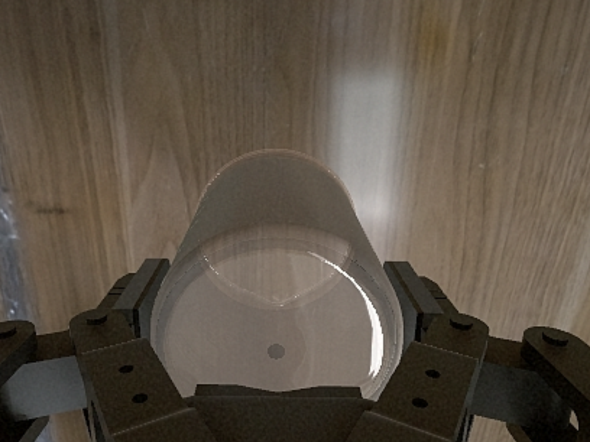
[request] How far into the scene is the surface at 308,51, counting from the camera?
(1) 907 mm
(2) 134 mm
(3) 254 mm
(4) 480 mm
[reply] 3
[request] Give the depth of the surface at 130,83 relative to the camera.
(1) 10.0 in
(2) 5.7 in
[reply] 1
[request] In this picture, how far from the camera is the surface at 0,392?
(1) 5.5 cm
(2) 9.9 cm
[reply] 2
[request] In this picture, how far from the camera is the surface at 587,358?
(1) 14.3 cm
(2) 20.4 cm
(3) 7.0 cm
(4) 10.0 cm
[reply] 4
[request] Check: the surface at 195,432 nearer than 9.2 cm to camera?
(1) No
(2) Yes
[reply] 2
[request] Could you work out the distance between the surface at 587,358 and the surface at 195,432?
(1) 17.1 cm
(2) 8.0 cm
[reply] 2
